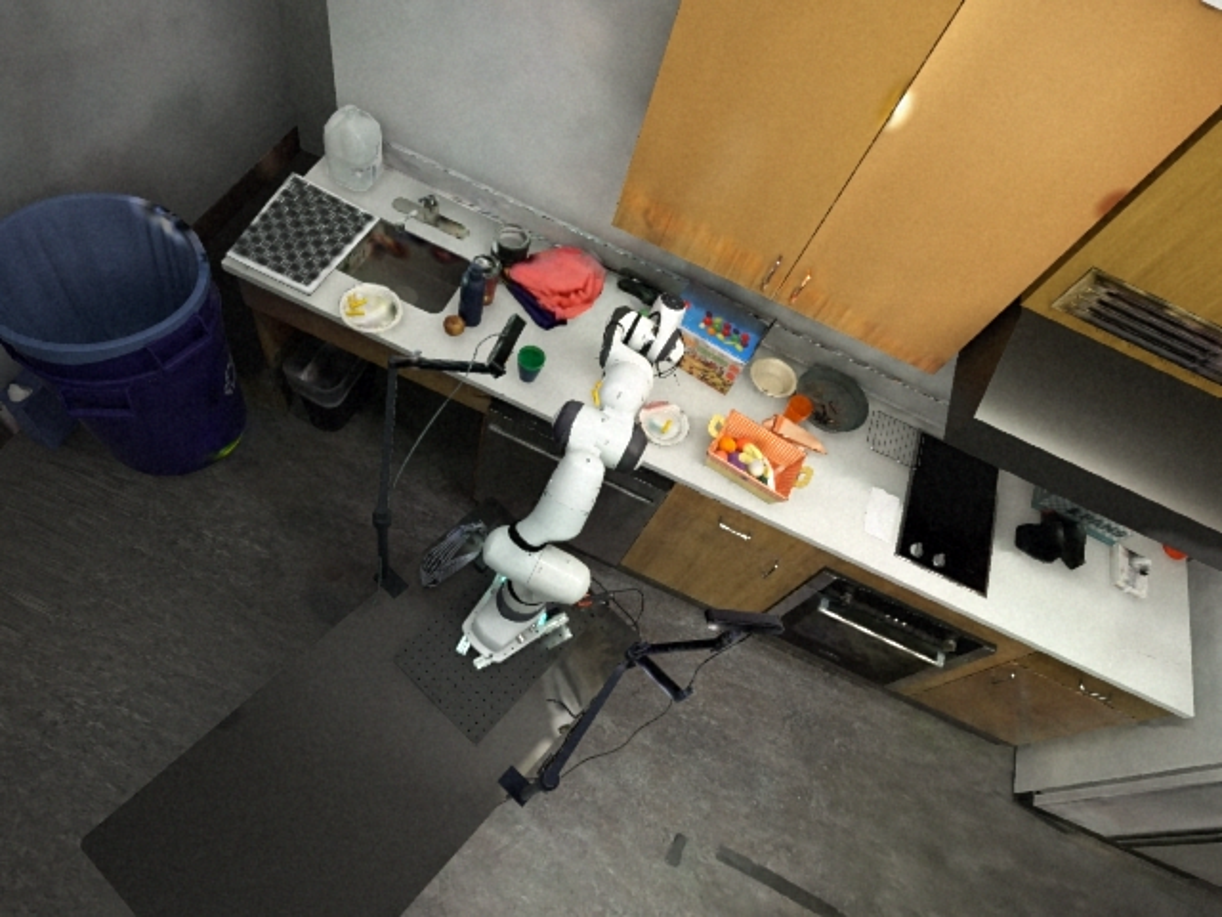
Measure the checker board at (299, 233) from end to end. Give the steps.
Actual size ≈ 28.6 cm
Opposite edges: (265, 206), (337, 264)
Size in pixels = √((337 − 265)² + (264 − 206)²) = 92 px
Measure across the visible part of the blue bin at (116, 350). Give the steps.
Actual size ≈ 93.9 cm
Opposite edges: (79, 193), (147, 475)
Size in pixels = √((147 − 79)² + (475 − 193)²) = 290 px
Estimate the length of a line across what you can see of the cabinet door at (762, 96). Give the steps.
Actual size ≈ 45.4 cm
Opposite edges: (670, 38), (861, 160)
Size in pixels = √((861 − 670)² + (160 − 38)²) = 227 px
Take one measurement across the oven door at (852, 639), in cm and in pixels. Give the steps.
Actual size ≈ 60.5 cm
Opposite edges: (777, 601), (930, 678)
Size in pixels = √((930 − 777)² + (678 − 601)²) = 171 px
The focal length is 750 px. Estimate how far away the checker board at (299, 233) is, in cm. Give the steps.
Distance from the camera = focal length × actual size ÷ size in pixels = 750 × 28.6 ÷ 92 = 233.2 cm
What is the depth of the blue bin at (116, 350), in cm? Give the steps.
Distance from the camera = focal length × actual size ÷ size in pixels = 750 × 93.9 ÷ 290 = 242.8 cm
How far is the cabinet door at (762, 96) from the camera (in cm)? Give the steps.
Distance from the camera = focal length × actual size ÷ size in pixels = 750 × 45.4 ÷ 227 = 150.0 cm
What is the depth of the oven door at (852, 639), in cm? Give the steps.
Distance from the camera = focal length × actual size ÷ size in pixels = 750 × 60.5 ÷ 171 = 265.4 cm
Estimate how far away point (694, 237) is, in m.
1.847
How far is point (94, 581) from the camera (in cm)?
251.1
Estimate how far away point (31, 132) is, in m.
2.230
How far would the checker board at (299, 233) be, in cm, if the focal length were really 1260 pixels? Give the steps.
Distance from the camera = focal length × actual size ÷ size in pixels = 1260 × 28.6 ÷ 92 = 391.7 cm
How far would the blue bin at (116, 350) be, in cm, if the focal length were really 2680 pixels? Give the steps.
Distance from the camera = focal length × actual size ÷ size in pixels = 2680 × 93.9 ÷ 290 = 867.8 cm
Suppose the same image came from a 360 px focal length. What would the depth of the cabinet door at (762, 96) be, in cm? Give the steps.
Distance from the camera = focal length × actual size ÷ size in pixels = 360 × 45.4 ÷ 227 = 72.0 cm
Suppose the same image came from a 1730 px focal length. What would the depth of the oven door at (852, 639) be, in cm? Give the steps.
Distance from the camera = focal length × actual size ÷ size in pixels = 1730 × 60.5 ÷ 171 = 612.1 cm
